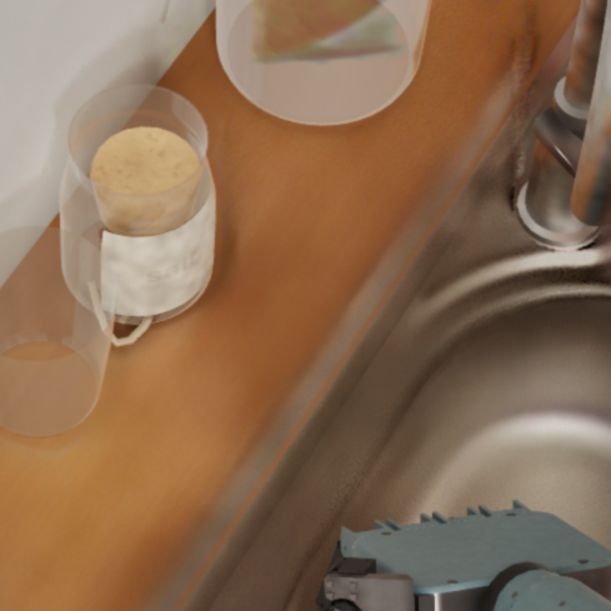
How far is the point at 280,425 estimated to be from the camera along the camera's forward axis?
1.644m

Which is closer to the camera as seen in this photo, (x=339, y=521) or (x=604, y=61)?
(x=604, y=61)

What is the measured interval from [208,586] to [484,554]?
23.1 centimetres

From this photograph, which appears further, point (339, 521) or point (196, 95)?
point (196, 95)

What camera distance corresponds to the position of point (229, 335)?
167.6 cm

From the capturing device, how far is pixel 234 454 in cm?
163.2

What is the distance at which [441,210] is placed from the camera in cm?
173.4

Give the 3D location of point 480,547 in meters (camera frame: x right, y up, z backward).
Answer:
(0.084, -0.117, -1.408)

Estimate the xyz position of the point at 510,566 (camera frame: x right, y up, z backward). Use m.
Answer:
(0.095, -0.122, -1.363)

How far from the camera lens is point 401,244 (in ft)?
5.637

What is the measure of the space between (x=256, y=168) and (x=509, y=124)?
0.514 feet

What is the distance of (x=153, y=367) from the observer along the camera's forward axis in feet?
5.449

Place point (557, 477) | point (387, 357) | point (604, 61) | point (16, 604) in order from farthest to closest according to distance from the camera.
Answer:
point (557, 477), point (387, 357), point (16, 604), point (604, 61)

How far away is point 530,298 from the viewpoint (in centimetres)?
170.1

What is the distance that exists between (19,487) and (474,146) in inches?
14.08

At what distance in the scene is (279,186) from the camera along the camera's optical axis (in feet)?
5.699

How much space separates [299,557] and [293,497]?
38 mm

